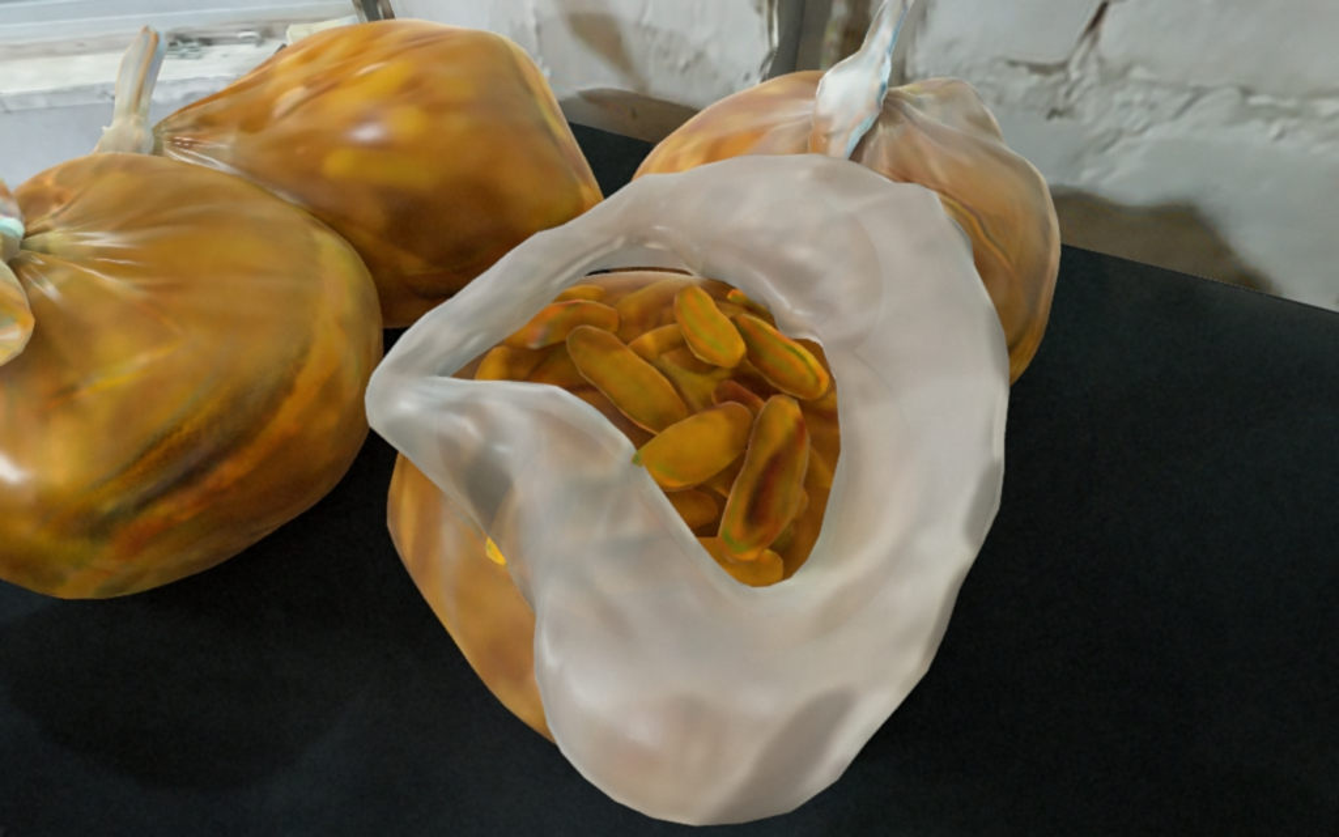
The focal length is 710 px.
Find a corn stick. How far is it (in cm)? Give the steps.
Position in the image: (657, 403)
Opposite edges: (608, 398), (643, 360)
Size in the image = √((643 − 608)² + (398 − 360)²) = 52 px
Real size ≈ 1.3 cm
Distance from the camera = focal length × real size / size in the image = 710 × 1.3 / 52 = 17.8 cm
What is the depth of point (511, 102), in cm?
28.0
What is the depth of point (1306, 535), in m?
0.258
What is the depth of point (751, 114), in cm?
25.1
